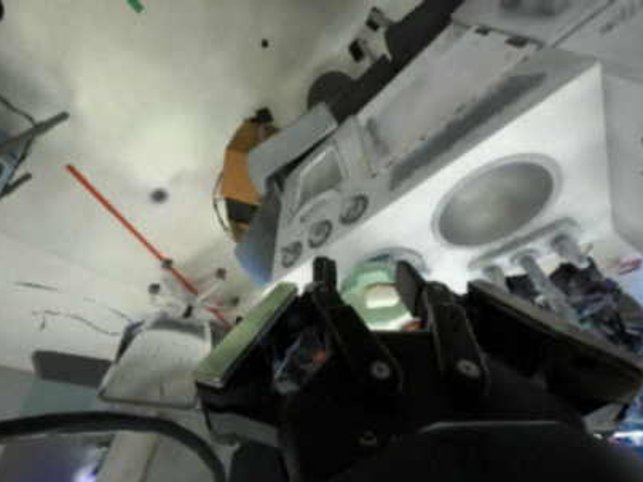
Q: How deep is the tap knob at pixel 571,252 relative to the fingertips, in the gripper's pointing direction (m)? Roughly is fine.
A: I'd say 0.17m.
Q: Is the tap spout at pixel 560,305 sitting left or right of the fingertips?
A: I'm going with right.
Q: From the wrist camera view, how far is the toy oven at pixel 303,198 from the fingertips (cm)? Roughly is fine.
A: My estimate: 44cm.
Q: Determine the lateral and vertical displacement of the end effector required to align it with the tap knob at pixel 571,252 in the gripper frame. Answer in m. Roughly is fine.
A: You'd move 0.33m right and 0.06m down.
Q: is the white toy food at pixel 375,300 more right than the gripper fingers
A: yes
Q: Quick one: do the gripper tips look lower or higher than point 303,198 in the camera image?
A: The gripper tips are lower in the camera image.
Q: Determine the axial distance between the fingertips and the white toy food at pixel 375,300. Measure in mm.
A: 176mm.
